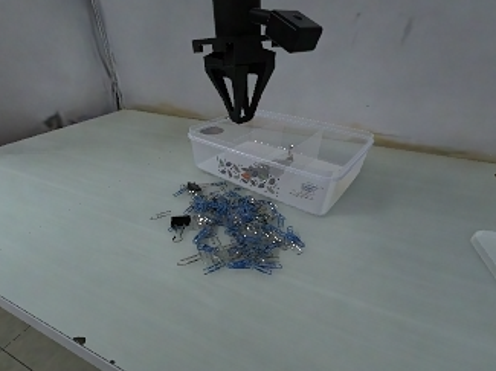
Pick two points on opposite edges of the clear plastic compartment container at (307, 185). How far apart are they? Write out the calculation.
True size ≈ 28.0 cm
Edges: (191, 141), (355, 175)
Size in the image = √((355 - 191)² + (175 - 141)²) = 167 px
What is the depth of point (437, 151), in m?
0.54
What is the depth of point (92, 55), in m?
0.70
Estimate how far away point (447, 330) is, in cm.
22.0
